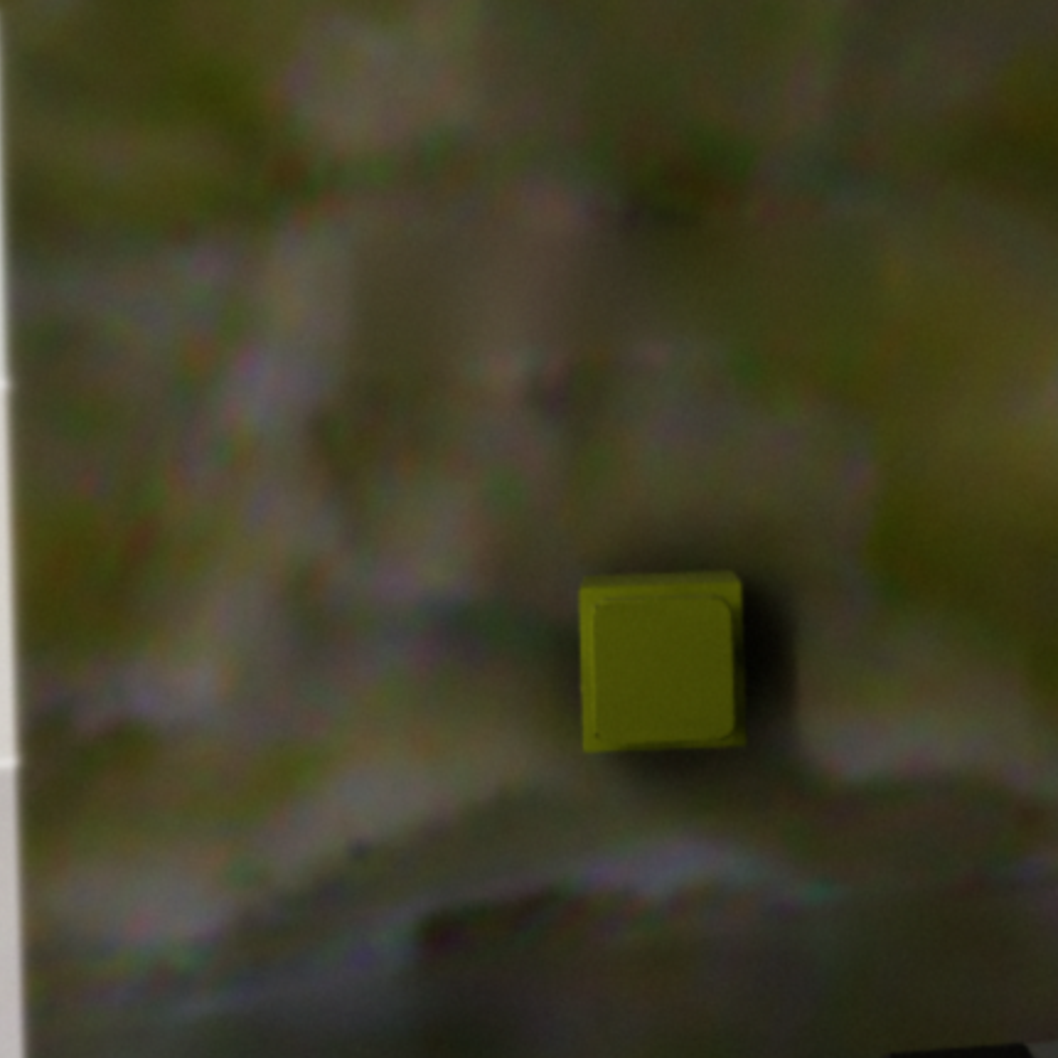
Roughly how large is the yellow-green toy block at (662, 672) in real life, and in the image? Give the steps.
Real size ≈ 1.7 cm
Edges: (659, 573), (665, 747)
Size in pixels = sqrt((665 - 659)^2 + (747 - 573)^2) = 174 px
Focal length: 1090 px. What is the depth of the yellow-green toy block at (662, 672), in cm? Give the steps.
Distance = focal length * real size / size in pixels = 1090 * 1.7 / 174 = 10.6 cm
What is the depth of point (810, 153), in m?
0.118
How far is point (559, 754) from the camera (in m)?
0.114
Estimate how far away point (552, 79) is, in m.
0.117
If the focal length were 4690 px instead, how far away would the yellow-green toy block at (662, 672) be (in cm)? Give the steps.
Distance = focal length * real size / size in pixels = 4690 * 1.7 / 174 = 45.8 cm
